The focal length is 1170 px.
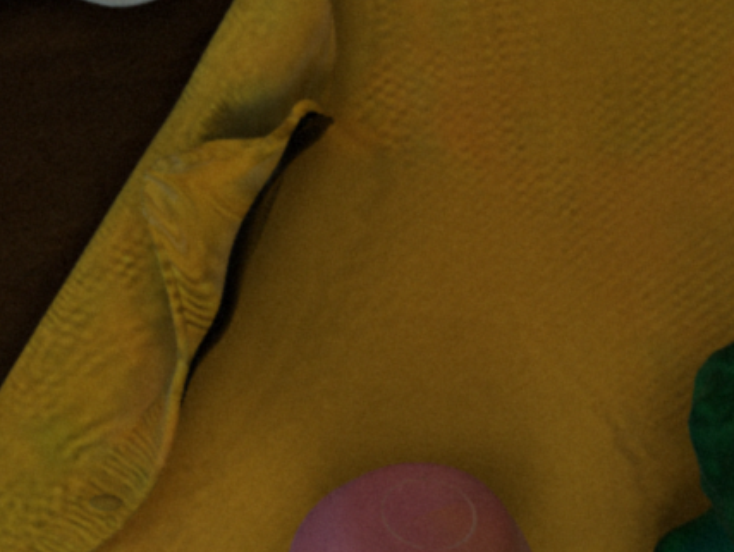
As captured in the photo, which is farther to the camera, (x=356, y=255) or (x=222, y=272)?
(x=356, y=255)

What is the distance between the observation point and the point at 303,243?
0.211m

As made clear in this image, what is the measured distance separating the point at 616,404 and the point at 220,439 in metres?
0.073

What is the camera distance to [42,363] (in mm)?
207

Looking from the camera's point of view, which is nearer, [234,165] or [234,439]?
[234,165]

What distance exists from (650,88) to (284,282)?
7.3 centimetres

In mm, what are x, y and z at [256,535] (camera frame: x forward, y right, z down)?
(220, -21, 49)

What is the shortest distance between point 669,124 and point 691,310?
34mm

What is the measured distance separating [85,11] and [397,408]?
9.0 centimetres

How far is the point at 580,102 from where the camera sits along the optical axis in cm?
20.7

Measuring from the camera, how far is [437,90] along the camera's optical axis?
20.7cm

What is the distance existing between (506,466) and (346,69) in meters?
0.078

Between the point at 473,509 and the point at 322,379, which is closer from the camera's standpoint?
the point at 473,509

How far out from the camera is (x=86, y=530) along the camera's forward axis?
0.705 feet

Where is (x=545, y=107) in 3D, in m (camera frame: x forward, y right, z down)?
(0.207, 0.031, -0.029)

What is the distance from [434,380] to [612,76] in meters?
0.063

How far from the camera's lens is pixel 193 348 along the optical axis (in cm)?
19.2

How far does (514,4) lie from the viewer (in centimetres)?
20.4

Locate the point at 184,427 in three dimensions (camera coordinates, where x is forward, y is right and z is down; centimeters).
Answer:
(21.7, -3.4, 2.8)

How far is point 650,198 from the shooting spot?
0.209 meters

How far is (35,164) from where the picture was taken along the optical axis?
212mm
